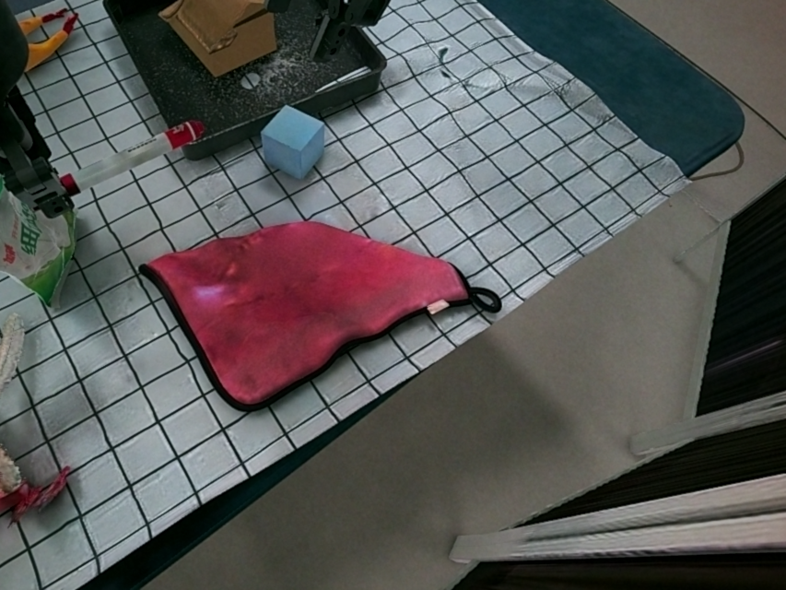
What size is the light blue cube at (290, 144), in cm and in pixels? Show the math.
Physical size: about 6.9 cm
Opposite edges: (279, 168), (306, 114)
Apparent size = sqrt((306 - 279)^2 + (168 - 114)^2) = 60 px
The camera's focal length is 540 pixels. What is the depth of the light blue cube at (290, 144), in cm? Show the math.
Distance = focal length * physical size / apparent size = 540 * 6.9 / 60 = 62.1 cm
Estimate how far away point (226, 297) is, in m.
0.561
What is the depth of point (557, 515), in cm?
81.7
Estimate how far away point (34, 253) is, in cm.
49.9
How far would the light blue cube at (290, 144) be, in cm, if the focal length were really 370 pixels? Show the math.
Distance = focal length * physical size / apparent size = 370 * 6.9 / 60 = 42.5 cm
